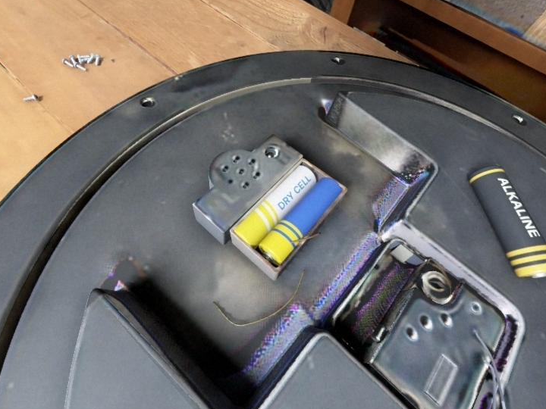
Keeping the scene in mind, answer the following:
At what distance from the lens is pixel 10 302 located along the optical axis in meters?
0.106

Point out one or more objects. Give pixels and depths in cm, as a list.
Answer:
- grey perforated block (236,192): 12.1 cm

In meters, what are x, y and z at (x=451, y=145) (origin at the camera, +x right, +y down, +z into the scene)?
(0.098, -0.033, 0.141)

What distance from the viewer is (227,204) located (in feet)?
0.386

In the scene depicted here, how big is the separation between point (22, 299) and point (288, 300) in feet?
0.371

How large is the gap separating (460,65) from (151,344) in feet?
1.581

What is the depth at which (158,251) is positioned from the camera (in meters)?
0.121

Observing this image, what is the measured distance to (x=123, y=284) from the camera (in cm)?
11.3

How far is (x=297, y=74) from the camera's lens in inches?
7.30

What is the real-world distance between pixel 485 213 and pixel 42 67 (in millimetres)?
325

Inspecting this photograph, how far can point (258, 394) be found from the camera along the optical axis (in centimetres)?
9.5

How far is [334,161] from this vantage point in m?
0.154

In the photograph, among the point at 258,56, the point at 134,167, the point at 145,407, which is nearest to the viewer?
the point at 145,407

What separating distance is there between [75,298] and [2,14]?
0.977ft

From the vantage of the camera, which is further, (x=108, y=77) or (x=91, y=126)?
(x=108, y=77)

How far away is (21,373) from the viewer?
0.097 metres

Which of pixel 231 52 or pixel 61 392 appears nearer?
pixel 61 392

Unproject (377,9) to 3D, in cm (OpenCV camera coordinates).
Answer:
(15.8, -29.6, 38.7)
